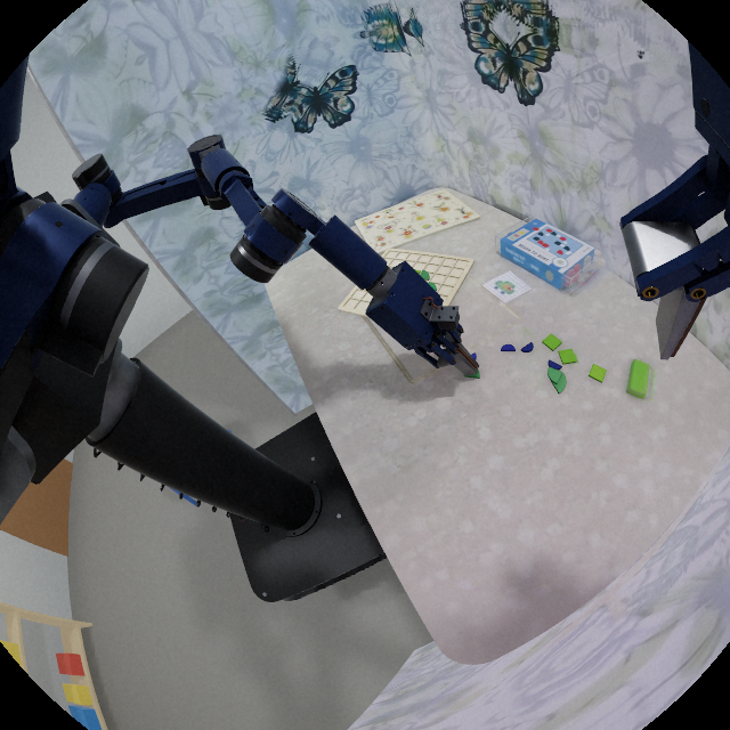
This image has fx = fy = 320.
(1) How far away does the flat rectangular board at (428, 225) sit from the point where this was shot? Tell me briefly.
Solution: About 75.9cm.
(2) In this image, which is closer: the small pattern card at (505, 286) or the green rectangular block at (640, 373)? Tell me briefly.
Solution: The green rectangular block is closer.
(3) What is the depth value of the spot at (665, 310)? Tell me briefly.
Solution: Roughly 8.9cm.
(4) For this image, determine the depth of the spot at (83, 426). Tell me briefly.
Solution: I'd estimate 22.8cm.
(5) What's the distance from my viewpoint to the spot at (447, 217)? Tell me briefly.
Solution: I'd estimate 75.9cm.
